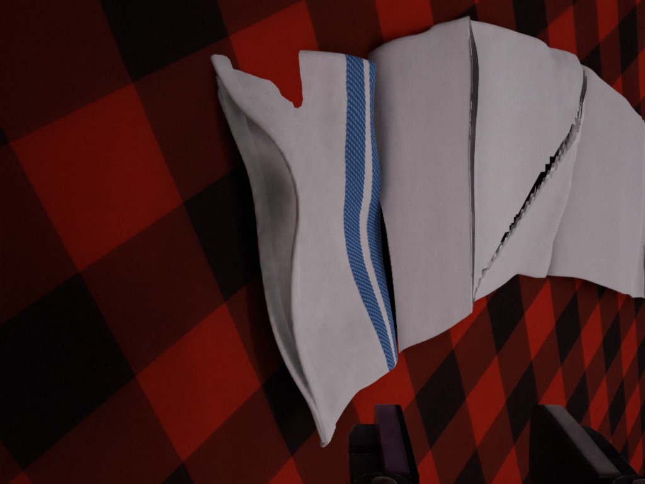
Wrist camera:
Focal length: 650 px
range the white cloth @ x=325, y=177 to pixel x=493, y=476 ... 264 millimeters.
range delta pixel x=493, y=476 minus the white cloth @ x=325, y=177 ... 160 millimeters.
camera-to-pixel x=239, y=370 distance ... 240 millimeters.
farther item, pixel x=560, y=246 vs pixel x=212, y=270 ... Pixel x=560, y=246.
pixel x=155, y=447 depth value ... 216 millimeters.
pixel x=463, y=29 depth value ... 314 millimeters.
